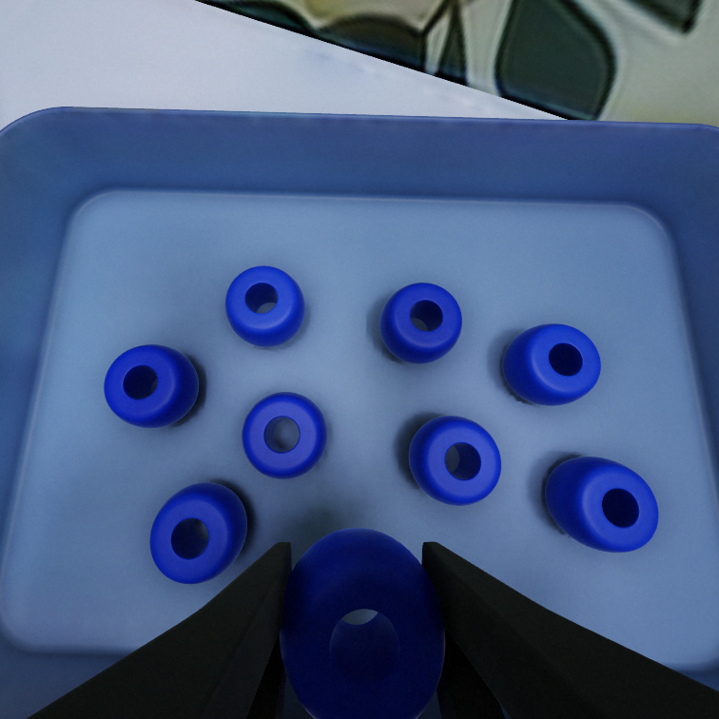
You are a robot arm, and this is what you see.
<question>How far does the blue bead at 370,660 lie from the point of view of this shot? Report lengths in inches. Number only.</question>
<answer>2.8</answer>
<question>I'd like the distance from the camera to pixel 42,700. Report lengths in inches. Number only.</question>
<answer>4.3</answer>
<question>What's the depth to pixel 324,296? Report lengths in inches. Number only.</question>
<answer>6.1</answer>
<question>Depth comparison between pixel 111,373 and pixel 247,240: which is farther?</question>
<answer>pixel 247,240</answer>
